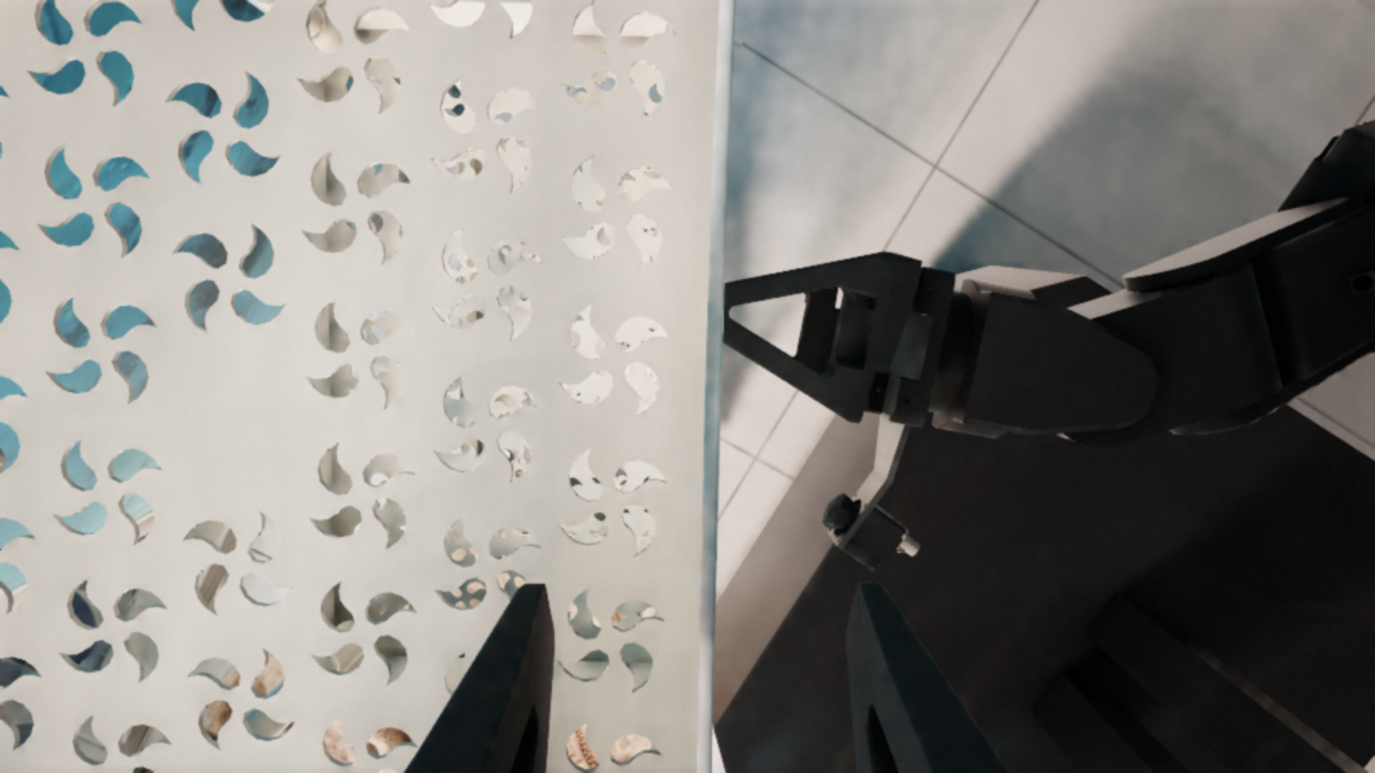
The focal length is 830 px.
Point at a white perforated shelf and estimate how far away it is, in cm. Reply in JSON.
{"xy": [271, 430], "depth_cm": 16.0}
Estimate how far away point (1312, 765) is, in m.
0.55
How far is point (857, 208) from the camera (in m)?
0.95
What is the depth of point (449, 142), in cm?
15.4
